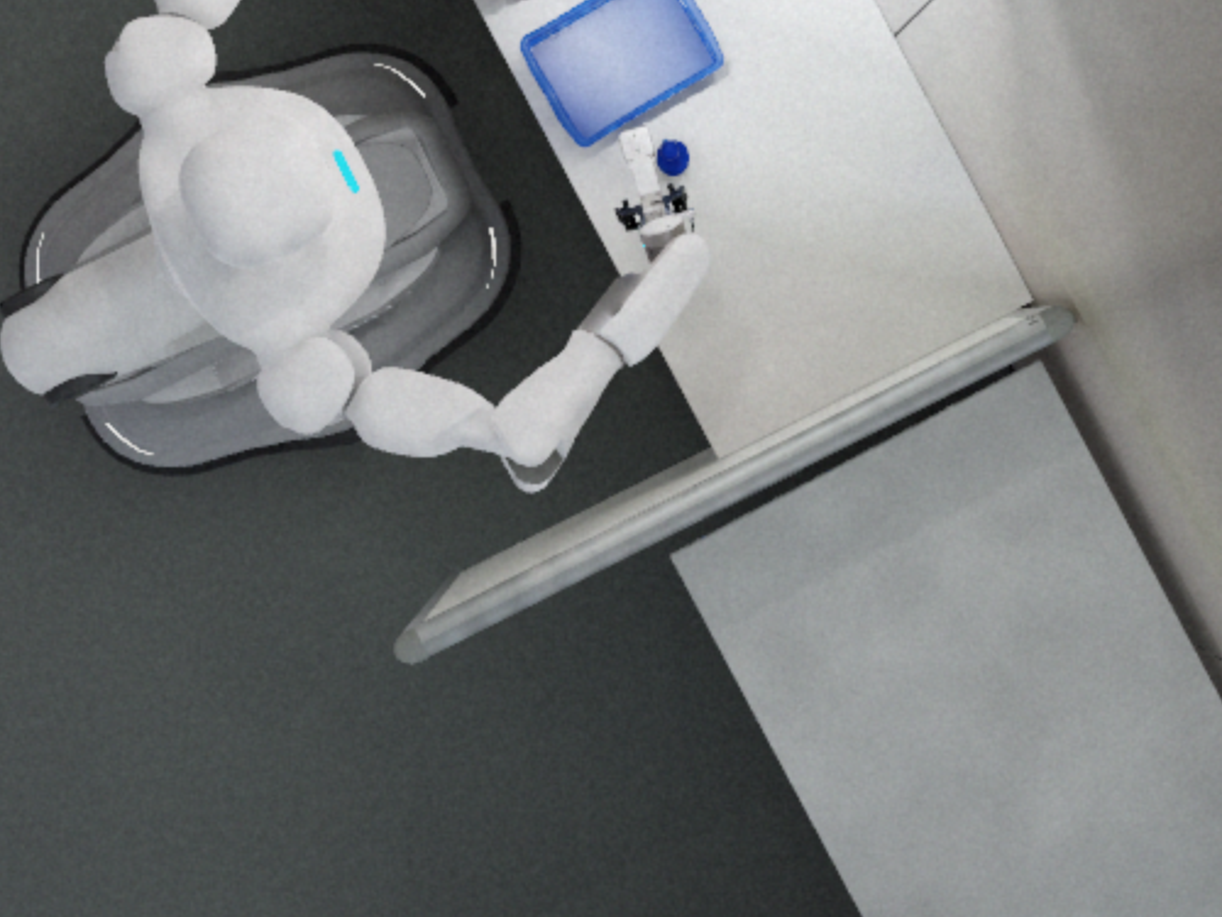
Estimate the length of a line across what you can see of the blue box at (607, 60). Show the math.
Physical size ~ 25.0 cm
Edge pixels: (546, 97), (698, 6)
Size in the image = sqrt((698 - 546)**2 + (97 - 6)**2) = 177 px
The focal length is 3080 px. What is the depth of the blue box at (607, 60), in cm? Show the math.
Depth = focal length * physical size / size in the image = 3080 * 25.0 / 177 = 435.0 cm
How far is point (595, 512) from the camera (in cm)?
474.7
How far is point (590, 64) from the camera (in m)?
4.40
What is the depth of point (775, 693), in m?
4.43
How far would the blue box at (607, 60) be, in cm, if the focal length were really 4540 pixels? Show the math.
Depth = focal length * physical size / size in the image = 4540 * 25.0 / 177 = 641.2 cm
